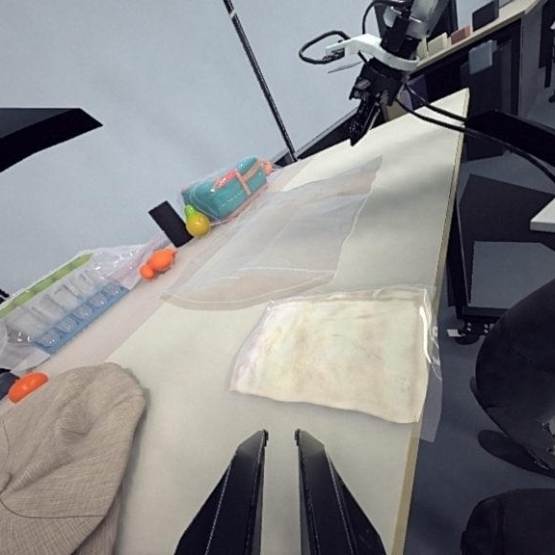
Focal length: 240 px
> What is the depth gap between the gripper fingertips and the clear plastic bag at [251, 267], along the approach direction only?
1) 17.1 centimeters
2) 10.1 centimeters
1)
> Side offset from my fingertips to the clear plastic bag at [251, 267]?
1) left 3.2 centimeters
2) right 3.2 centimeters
1)
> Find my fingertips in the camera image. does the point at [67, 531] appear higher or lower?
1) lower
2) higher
1)
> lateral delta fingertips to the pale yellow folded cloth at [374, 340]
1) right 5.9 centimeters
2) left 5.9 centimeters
1)
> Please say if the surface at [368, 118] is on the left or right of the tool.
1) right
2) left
1)
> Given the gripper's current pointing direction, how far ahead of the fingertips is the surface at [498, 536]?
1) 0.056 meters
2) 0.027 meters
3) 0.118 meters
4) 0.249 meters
3)
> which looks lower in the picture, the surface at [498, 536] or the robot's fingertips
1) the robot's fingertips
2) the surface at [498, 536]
2)
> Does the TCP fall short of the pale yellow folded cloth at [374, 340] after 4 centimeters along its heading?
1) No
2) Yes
2)
